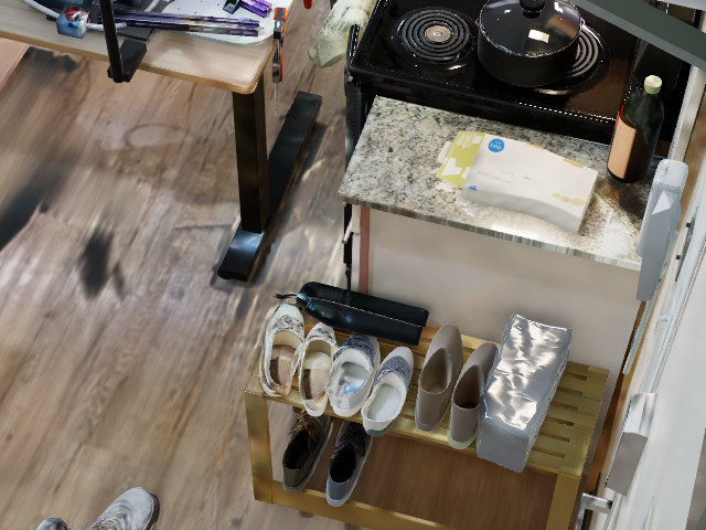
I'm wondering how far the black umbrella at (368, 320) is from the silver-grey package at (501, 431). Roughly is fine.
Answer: roughly 0.4 metres
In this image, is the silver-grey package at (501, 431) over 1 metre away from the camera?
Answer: yes
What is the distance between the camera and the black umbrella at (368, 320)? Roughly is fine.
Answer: roughly 2.9 metres
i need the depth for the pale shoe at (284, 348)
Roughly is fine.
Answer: roughly 2.9 metres
